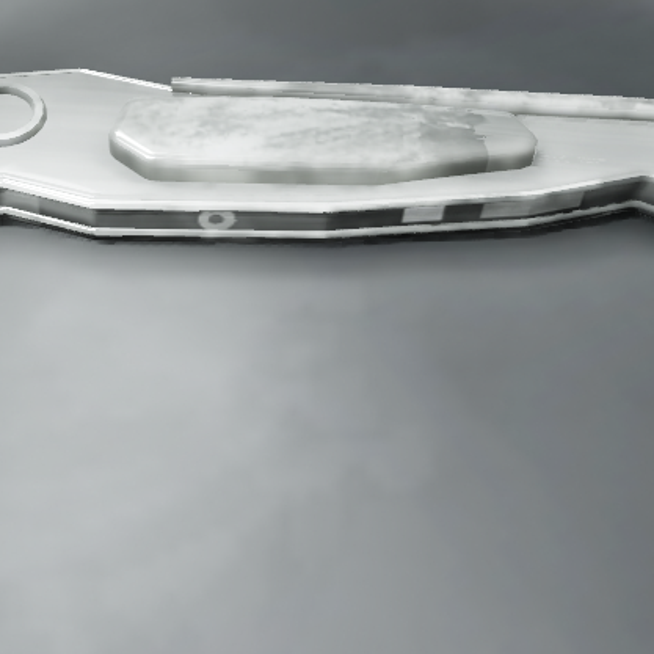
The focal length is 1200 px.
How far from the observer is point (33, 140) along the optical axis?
144mm

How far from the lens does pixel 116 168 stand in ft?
0.468

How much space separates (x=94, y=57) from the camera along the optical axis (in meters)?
0.168

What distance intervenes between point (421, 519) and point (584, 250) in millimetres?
44

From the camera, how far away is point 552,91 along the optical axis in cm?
17.2

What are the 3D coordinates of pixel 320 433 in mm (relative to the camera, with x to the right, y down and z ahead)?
(-1, 11, 133)

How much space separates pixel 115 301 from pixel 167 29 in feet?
0.173

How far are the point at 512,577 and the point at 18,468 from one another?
51 millimetres

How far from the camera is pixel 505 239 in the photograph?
0.153m

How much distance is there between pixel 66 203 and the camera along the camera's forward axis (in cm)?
14.0

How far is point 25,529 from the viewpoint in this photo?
0.401 ft

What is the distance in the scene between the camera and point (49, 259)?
143 mm

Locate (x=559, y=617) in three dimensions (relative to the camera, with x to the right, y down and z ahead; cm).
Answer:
(2.1, 2.7, 12.4)

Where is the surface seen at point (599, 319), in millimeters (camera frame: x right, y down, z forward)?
(31, -1, 147)

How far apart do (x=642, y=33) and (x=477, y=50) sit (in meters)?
0.025

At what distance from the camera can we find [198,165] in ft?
0.461
